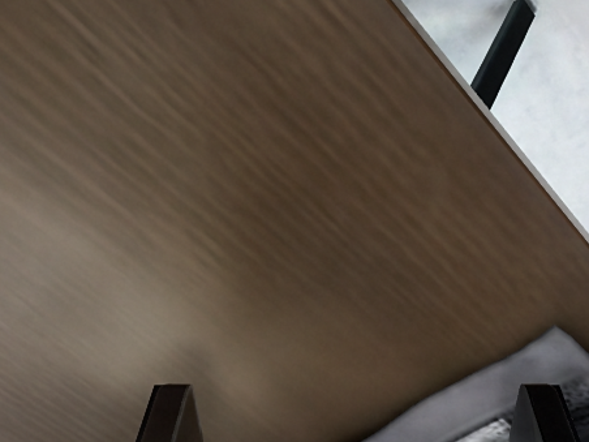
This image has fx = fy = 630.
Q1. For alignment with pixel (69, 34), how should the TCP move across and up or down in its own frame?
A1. 51 mm to the left, then 77 mm up

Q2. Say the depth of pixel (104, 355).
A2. 150 mm

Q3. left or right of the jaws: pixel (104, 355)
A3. Left

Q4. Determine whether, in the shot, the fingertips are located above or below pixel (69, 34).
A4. Below

